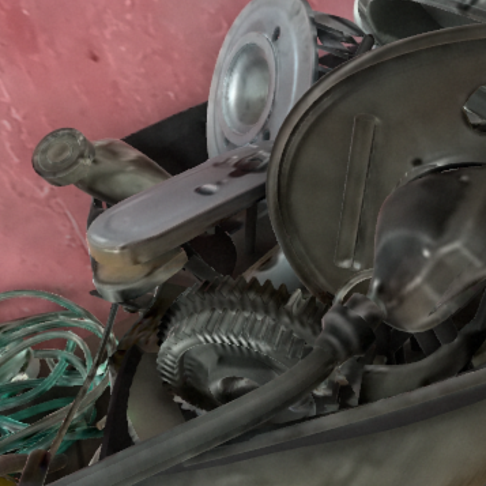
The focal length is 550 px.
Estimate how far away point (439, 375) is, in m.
0.180
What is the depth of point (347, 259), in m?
0.238
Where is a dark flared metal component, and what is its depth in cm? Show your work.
Pixel: (479, 213)
Edge pixels: (386, 196), (473, 298)
Apparent size = sqrt((473 - 386)**2 + (298 - 196)**2) = 134 px
Actual size ~ 4.3 cm
Distance from the camera = focal length * actual size / apparent size = 550 * 4.3 / 134 = 17.6 cm
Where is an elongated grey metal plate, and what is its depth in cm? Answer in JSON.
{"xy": [127, 245], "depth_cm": 21.5}
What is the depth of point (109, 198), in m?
0.348
